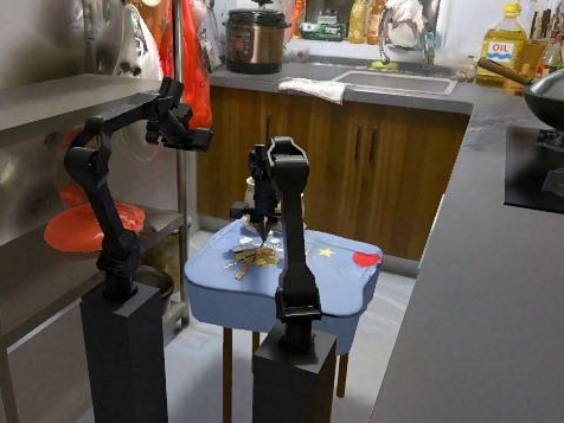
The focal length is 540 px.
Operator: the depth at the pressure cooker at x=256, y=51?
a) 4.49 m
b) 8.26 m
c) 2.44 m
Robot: c
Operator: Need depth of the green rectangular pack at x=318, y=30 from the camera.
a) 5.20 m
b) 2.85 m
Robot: b
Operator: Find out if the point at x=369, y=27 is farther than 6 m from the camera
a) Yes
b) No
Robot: b
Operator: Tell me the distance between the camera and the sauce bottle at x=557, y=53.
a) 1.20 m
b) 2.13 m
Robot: b
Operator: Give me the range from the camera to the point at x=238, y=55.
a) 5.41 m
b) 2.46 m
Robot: b
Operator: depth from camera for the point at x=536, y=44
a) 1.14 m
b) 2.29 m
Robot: b
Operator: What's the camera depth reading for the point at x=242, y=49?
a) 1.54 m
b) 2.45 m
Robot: b
